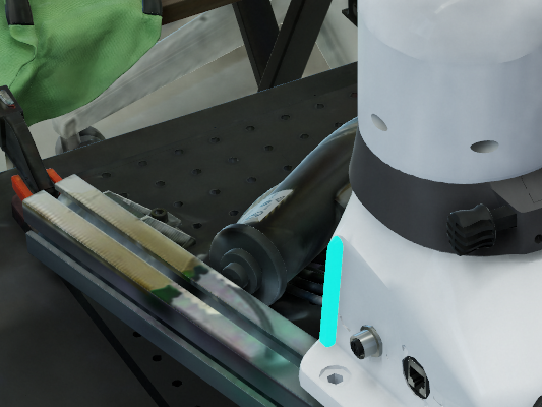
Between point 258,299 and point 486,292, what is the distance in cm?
23.4

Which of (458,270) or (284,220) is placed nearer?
(458,270)

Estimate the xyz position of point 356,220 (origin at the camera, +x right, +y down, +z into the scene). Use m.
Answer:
(0.043, 0.009, 1.236)

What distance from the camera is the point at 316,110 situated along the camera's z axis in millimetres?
1570

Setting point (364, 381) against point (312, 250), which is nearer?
point (364, 381)

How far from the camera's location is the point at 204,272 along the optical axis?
4.505 feet

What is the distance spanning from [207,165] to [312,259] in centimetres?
14.0

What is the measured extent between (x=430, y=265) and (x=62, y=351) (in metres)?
0.287

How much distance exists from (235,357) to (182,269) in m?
0.079

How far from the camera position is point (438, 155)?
1.177 m

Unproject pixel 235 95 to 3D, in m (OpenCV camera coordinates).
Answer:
(-0.042, -0.128, 2.874)

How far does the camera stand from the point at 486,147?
1.175 metres

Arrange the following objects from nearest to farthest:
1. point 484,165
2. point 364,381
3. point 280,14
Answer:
point 484,165 → point 364,381 → point 280,14

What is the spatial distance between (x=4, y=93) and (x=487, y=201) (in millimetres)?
446

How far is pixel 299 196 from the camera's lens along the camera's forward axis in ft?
4.617

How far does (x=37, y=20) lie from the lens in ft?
5.565

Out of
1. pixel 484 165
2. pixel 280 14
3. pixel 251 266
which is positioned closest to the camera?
pixel 484 165

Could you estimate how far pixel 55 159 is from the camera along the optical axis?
61.15 inches

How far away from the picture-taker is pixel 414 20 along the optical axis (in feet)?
3.768

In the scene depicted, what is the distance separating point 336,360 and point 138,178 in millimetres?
281

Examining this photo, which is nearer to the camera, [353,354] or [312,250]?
[353,354]

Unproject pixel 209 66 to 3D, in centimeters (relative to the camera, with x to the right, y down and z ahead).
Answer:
(-7.3, -16.4, 292.3)

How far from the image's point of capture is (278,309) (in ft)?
4.610
